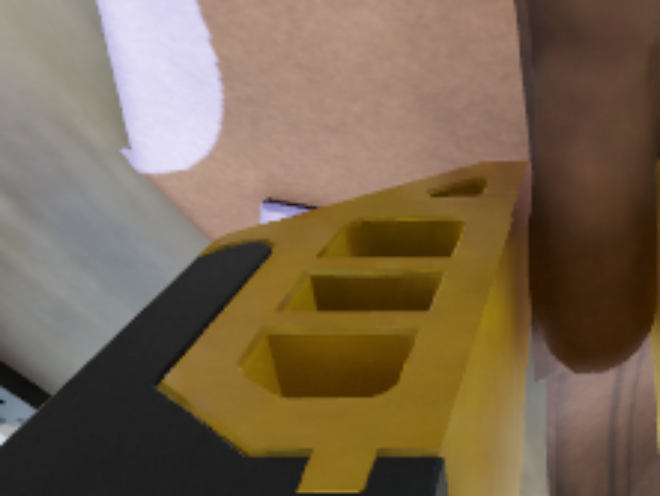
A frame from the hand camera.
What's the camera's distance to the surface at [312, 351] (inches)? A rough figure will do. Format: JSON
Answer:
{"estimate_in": 3}
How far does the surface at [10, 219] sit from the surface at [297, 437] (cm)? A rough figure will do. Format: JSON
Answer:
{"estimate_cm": 35}
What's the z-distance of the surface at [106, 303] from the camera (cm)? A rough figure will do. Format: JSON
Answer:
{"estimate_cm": 46}
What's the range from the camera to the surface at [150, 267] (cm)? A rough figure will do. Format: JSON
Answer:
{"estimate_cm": 42}
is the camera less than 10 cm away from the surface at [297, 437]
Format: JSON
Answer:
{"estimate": true}
